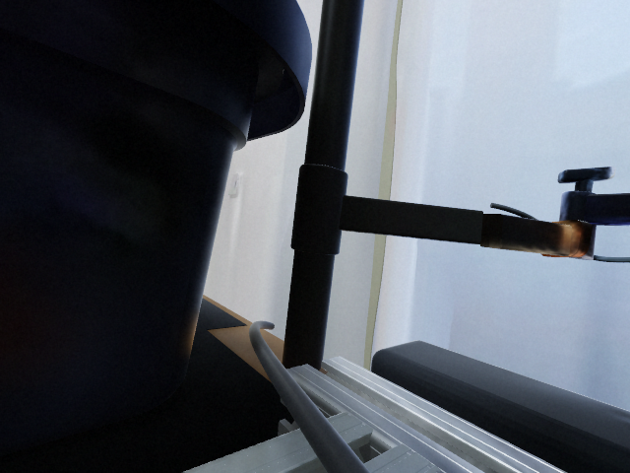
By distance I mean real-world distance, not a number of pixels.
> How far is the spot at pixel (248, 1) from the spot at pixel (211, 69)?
1.3 in
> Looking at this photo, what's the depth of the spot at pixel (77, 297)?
4.9 in
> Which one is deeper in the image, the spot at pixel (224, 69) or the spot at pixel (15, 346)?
the spot at pixel (224, 69)
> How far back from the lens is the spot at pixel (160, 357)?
6.0 in
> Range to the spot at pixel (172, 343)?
6.2 in
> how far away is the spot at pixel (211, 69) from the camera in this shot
5.5 in
